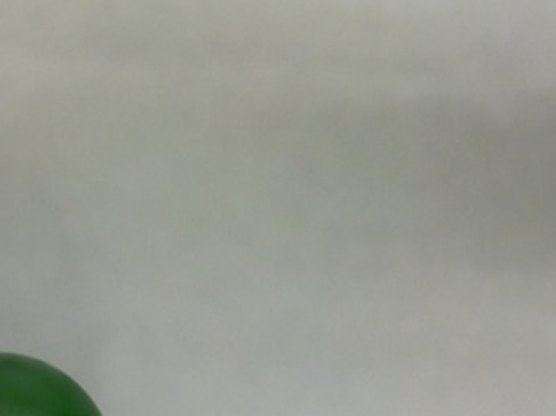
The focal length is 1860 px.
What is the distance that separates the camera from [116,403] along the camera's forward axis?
1.289 ft

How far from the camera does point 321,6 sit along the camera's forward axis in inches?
21.58

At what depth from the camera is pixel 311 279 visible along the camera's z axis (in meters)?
0.439

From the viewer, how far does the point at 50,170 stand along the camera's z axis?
1.508ft

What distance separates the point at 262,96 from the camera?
1.648 ft

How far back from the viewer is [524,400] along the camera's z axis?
414 mm

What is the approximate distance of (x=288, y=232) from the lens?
0.453m

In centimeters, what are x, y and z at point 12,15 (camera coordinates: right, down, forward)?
(-7.5, -5.4, 51.9)

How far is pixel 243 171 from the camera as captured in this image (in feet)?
1.546

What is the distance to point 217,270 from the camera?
43.6 centimetres
